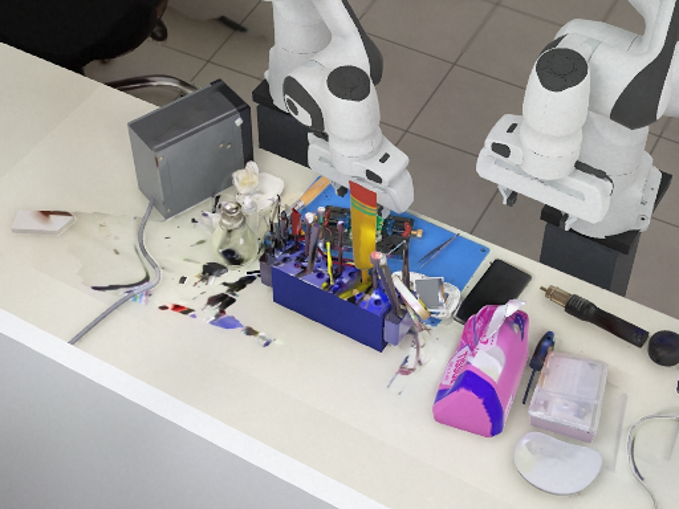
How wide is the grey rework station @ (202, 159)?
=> 0.2 meters
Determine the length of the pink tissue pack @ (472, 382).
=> 0.2 meters
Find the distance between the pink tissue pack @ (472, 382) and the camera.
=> 2.0 meters
